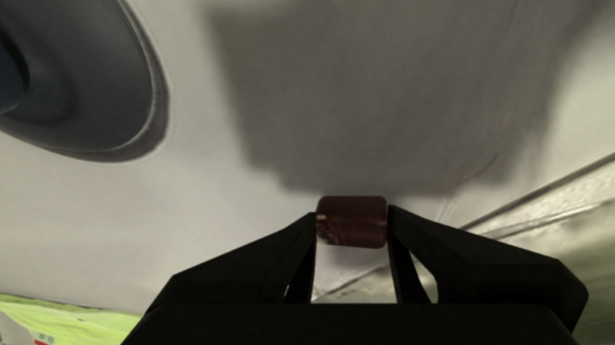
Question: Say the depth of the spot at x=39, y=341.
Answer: 46.6 cm.

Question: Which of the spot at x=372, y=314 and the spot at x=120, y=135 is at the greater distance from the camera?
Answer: The spot at x=120, y=135.

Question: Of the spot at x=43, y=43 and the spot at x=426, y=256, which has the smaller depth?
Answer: The spot at x=426, y=256.

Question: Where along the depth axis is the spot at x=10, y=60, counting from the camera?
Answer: 11.0 cm.

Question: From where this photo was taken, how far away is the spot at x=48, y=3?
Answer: 10.4 cm.

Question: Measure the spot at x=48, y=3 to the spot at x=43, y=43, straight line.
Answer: 1.6 cm.

